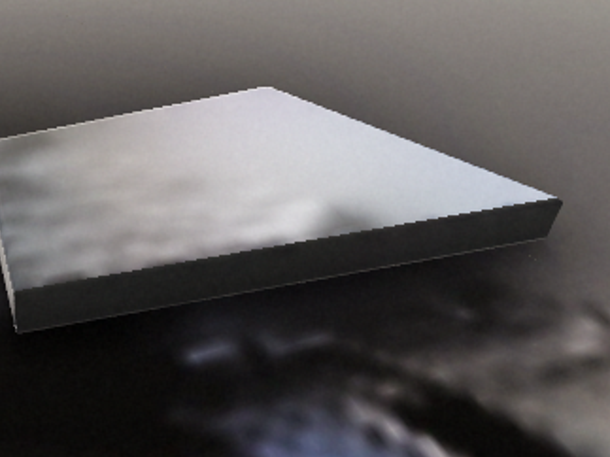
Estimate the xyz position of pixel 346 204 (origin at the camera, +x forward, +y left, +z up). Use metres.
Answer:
(0.109, -0.005, 0.003)

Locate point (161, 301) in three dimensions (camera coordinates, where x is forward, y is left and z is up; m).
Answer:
(0.098, 0.017, -0.009)

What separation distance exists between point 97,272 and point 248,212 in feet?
0.073

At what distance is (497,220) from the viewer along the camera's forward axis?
11.6 centimetres

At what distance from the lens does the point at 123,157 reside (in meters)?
0.109

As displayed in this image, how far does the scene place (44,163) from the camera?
10.5 cm

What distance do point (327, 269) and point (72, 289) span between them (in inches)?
1.32

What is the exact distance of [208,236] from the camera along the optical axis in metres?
0.099

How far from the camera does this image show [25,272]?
89 millimetres

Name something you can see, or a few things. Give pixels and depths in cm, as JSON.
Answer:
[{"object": "flat grey slab", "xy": [218, 231], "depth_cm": 10.1}]

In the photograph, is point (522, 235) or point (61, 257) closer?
point (61, 257)

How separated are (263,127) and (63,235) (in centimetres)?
3.7

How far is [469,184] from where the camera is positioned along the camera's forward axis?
118mm

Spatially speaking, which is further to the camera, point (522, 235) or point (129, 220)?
point (522, 235)

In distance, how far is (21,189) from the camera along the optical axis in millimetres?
100

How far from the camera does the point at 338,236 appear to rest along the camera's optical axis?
0.105m

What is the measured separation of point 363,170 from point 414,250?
0.013 meters
